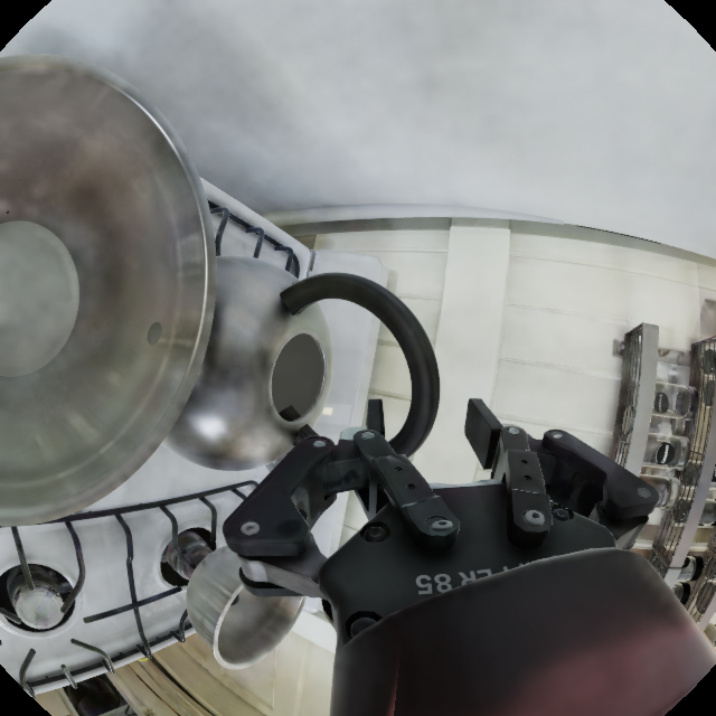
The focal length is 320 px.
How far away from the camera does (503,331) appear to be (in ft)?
1.484

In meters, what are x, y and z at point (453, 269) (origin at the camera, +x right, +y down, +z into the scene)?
(0.150, -0.140, 0.482)

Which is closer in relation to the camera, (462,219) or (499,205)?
(499,205)

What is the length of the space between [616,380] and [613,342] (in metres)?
0.056

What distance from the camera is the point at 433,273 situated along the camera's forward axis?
513 millimetres

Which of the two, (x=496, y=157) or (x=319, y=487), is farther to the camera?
(x=496, y=157)

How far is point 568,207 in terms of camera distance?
31.9 cm

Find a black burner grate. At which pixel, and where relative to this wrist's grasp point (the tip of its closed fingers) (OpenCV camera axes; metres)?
(224, 219), offset (-0.171, -0.171, 0.120)

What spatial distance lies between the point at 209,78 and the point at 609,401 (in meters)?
0.633

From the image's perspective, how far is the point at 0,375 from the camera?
0.395 ft

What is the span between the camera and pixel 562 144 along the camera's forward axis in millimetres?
223

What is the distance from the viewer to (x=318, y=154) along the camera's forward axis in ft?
1.156

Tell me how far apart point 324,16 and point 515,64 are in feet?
0.488

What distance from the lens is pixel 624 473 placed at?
83mm

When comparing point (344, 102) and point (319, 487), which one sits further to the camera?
point (344, 102)

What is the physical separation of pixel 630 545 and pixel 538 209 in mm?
408

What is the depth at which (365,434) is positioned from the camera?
123 mm

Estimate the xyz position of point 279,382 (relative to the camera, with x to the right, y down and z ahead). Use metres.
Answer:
(-0.090, 0.027, 0.362)
